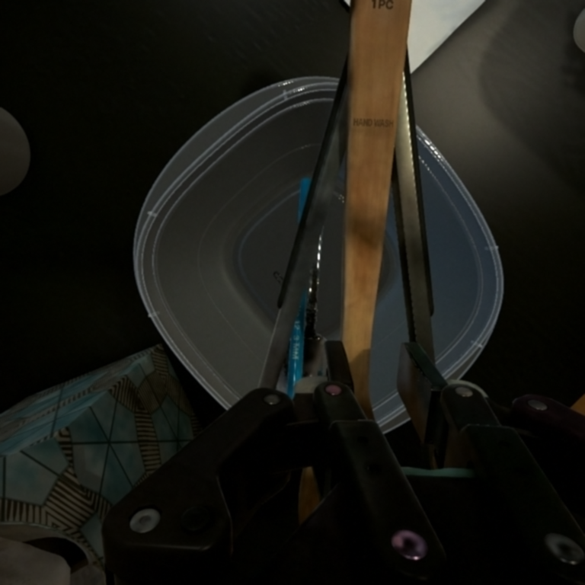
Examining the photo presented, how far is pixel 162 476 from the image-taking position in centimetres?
8.7

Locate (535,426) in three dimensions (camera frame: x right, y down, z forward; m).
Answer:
(0.066, 0.036, 0.112)

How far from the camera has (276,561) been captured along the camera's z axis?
0.238 feet

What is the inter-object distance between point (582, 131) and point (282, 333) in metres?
0.241

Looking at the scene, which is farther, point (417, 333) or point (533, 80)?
point (533, 80)

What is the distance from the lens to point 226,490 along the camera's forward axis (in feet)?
0.332

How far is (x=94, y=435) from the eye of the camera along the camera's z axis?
188 millimetres

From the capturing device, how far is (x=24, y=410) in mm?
252

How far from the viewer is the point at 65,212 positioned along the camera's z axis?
277 mm

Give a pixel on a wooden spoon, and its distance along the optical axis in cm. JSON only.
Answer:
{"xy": [371, 123], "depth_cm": 16.5}

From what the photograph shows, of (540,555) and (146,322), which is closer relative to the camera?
(540,555)

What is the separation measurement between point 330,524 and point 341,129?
14.6 cm

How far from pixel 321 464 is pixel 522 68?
0.898 feet

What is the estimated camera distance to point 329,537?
76 mm

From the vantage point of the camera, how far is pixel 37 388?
298mm

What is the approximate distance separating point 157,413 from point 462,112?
26.8cm

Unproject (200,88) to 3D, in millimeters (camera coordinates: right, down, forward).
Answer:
(-58, -130, 264)

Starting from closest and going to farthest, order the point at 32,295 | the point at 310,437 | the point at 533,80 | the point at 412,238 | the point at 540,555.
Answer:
the point at 540,555
the point at 310,437
the point at 412,238
the point at 533,80
the point at 32,295
